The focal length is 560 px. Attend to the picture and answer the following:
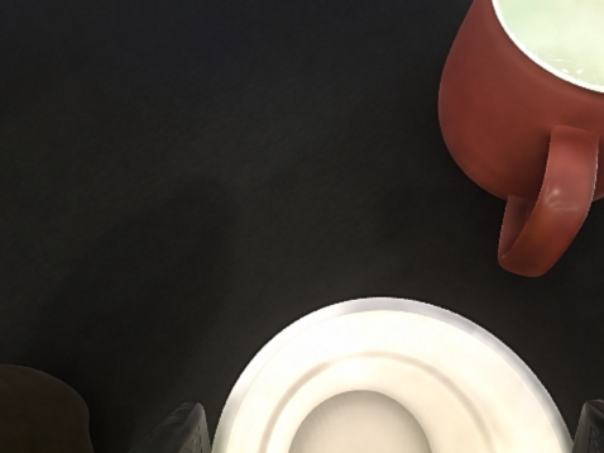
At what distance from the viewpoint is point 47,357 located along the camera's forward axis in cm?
23.0

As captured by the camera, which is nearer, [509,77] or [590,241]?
[509,77]

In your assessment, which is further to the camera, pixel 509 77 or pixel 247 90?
pixel 247 90

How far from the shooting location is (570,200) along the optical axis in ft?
0.55

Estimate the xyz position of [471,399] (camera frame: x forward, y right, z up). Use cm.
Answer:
(14.3, 4.4, -4.4)

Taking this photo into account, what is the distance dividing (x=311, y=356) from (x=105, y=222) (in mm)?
148

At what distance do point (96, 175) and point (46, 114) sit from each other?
0.04 metres

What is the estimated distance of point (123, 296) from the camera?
0.781ft

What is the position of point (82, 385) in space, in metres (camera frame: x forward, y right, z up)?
(0.225, -0.084, -0.061)

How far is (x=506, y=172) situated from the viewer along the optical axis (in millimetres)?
210

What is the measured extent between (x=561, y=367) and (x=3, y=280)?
0.756 feet

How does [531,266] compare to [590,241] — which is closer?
[531,266]

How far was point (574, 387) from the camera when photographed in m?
0.21

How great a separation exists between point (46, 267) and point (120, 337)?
47 millimetres

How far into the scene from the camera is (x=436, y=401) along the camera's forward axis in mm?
161

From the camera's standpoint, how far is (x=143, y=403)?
22.1 cm

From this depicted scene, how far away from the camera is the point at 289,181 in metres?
0.25

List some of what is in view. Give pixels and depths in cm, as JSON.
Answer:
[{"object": "red mug", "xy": [588, 37], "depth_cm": 24.4}]
